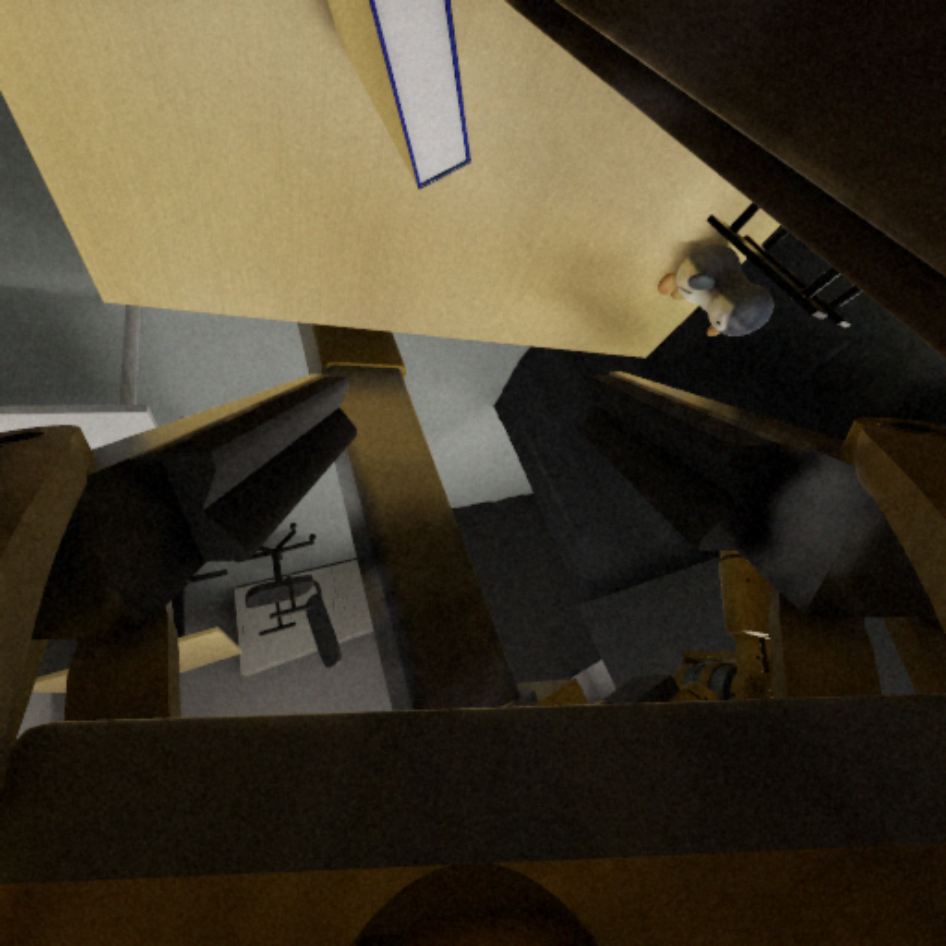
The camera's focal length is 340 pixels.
required lateral move for the surface at (157,60): left
in-plane offset from the tool axis to the blue book at (394,74) (inches): left 1.4, up 5.5
three-part TCP move to the surface at (390,17) (inches): left 1.3, up 6.0, forward 4.2
range to the surface at (263,24) from gripper tips (inches): 17.1
forward reach from the gripper tips to the blue book at (394,74) (inches): 4.7
